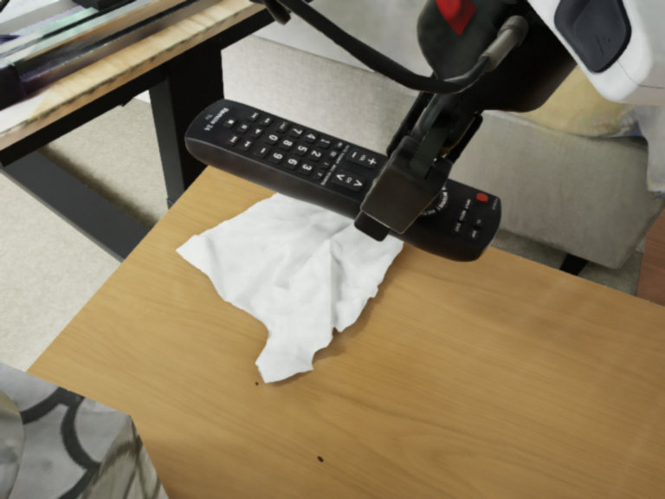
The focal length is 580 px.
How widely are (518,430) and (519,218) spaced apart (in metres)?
1.019

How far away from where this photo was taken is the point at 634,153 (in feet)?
3.671

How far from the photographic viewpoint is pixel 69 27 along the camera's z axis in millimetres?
642

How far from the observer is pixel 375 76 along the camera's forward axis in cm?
123.5

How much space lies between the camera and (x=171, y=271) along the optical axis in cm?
43.9

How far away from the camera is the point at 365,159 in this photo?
380 mm

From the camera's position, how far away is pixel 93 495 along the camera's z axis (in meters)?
0.217

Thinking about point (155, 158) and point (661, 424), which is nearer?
point (661, 424)

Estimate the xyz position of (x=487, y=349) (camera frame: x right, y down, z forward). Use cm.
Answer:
(11.0, 7.1, 41.4)

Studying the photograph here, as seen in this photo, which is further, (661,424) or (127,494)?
(661,424)

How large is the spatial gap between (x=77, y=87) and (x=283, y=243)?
0.348 meters

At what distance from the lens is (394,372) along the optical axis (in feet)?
1.300

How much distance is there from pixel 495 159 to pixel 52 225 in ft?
3.488

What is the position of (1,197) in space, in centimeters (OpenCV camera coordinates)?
(-84.1, -13.3, 147.4)

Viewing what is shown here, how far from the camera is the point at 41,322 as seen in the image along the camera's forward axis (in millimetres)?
1256

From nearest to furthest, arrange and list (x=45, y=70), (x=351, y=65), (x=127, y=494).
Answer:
(x=127, y=494) < (x=45, y=70) < (x=351, y=65)

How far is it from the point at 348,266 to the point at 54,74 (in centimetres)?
41.6
